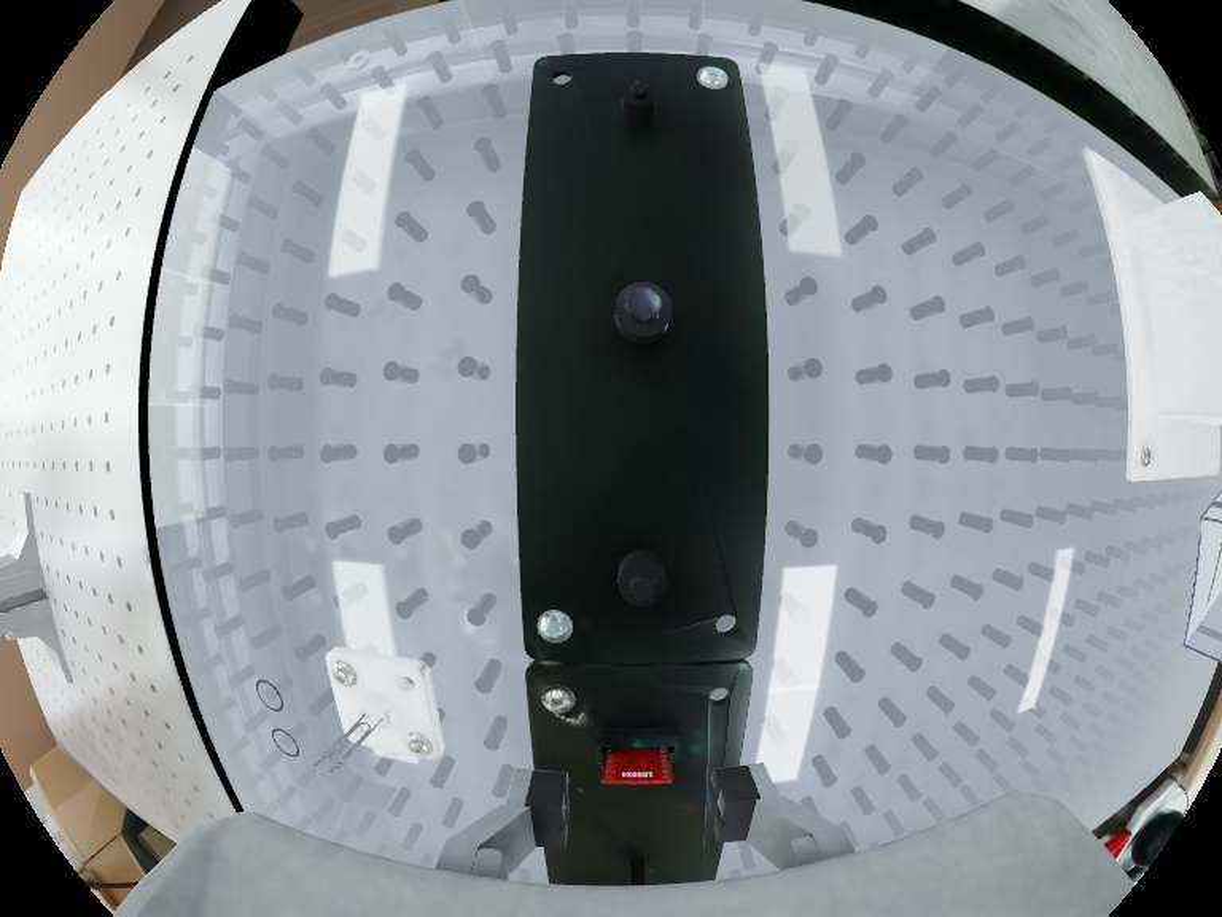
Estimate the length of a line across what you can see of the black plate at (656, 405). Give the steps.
Actual size ~ 7.0 cm
Edge pixels: (515, 358), (768, 358)
Size in pixels = 768 - 515 = 253 px
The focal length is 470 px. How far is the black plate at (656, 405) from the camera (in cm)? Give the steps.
Distance = focal length * actual size / size in pixels = 470 * 7.0 / 253 = 13.0 cm
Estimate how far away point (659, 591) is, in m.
0.117
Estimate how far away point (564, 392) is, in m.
0.124
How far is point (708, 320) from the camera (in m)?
0.122
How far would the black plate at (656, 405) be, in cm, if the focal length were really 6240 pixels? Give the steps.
Distance = focal length * actual size / size in pixels = 6240 * 7.0 / 253 = 172.6 cm
